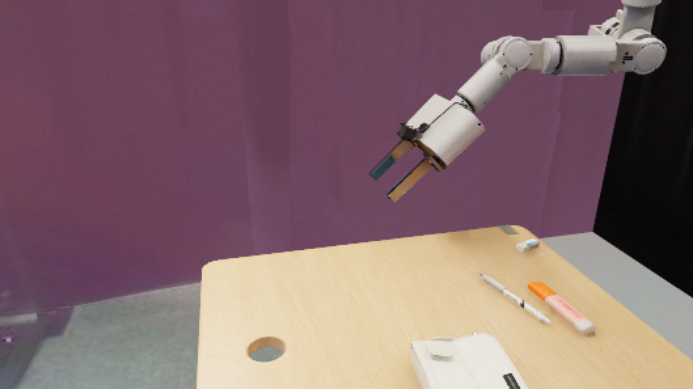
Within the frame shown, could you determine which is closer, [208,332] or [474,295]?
[208,332]

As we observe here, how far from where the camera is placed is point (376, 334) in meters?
0.681

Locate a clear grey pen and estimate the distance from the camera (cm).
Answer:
(501,287), 76.6 cm

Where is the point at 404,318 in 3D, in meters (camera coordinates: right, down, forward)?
(0.081, 0.174, 0.713)

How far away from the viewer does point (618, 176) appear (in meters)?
2.175

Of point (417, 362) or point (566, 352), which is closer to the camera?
point (417, 362)

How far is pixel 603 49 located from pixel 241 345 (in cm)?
78.3

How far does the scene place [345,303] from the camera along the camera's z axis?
749mm

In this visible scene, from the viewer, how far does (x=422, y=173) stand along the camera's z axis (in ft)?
2.855

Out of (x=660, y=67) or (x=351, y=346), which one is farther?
(x=660, y=67)

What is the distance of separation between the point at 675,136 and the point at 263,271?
1.752m

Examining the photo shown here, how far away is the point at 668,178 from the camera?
76.21 inches

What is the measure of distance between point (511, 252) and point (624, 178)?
154.2 centimetres

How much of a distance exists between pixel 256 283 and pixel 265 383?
22.1 cm

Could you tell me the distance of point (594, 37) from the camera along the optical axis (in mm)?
920

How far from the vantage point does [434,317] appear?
2.346 ft

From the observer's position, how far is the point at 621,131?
214.1 centimetres

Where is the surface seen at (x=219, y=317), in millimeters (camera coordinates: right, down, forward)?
(-179, 173, 720)

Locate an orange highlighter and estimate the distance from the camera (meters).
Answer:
(575, 317), 0.689 meters
